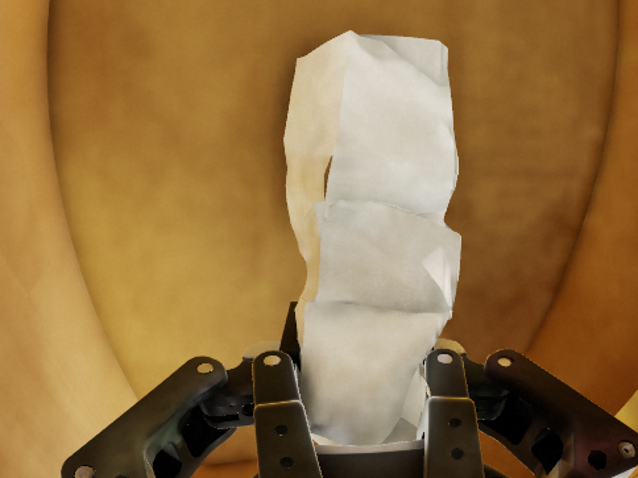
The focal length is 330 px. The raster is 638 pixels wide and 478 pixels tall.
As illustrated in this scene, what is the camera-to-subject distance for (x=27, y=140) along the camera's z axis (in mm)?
84

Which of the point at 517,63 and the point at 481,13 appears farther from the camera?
the point at 517,63

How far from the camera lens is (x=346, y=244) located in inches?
3.49

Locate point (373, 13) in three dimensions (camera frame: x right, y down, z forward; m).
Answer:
(0.024, -0.102, 0.122)

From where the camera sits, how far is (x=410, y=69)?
0.301ft

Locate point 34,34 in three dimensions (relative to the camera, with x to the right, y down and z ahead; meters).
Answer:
(-0.112, -0.075, 0.074)

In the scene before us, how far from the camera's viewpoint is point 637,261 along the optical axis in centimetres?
20.3

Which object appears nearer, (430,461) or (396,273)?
(430,461)

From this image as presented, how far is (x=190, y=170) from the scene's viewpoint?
5.22 inches

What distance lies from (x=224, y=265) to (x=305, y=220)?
0.270 ft

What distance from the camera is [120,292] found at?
0.148 metres

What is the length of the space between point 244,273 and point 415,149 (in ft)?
0.366

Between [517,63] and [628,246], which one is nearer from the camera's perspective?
[517,63]

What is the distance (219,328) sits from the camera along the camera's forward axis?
0.177 m

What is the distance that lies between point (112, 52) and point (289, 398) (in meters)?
0.140

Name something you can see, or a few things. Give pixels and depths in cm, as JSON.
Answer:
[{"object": "white napkin", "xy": [353, 109], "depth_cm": 8.3}]

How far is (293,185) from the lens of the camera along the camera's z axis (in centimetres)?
11.6

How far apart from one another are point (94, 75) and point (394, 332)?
0.148 m
